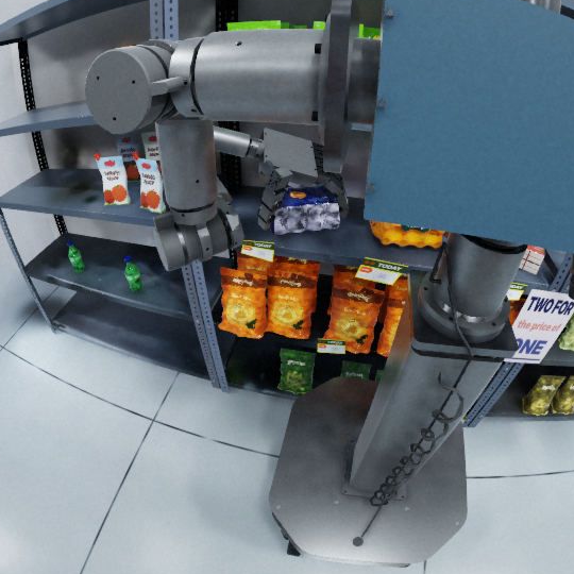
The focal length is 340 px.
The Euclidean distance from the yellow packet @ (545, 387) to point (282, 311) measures 1.198 meters.
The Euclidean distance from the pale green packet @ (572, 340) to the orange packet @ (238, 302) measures 1.281 meters.
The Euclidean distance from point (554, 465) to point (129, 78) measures 1.936 meters.
